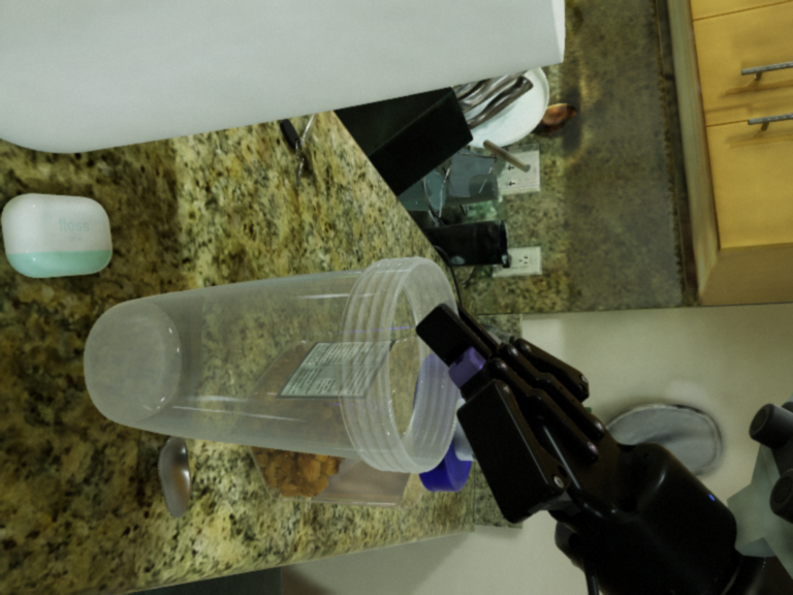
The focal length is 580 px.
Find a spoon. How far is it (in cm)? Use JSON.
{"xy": [180, 487], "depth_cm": 40.5}
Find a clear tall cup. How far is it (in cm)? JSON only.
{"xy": [157, 362], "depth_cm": 28.2}
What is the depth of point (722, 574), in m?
0.27
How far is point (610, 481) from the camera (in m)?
0.28
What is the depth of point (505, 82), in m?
0.88
